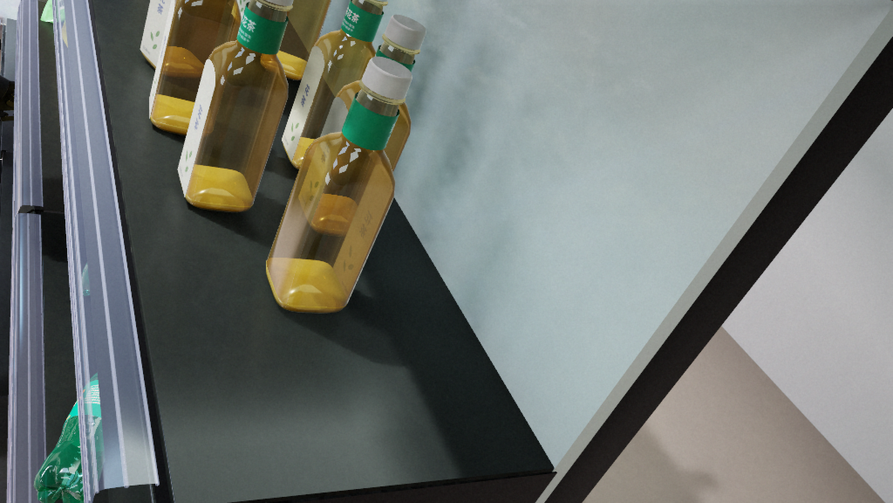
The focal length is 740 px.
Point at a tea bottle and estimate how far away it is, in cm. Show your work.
Location: (227, 170)
Opposite edges: (197, 94), (281, 116)
Size in the image = sqrt((281 - 197)^2 + (116 - 94)^2) = 87 px
Physical size ≈ 7.2 cm
Depth = focal length * physical size / size in the image = 740 * 7.2 / 87 = 61.2 cm
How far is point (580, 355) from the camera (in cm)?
52.5
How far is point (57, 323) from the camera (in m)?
1.009
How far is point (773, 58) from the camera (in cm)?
41.5
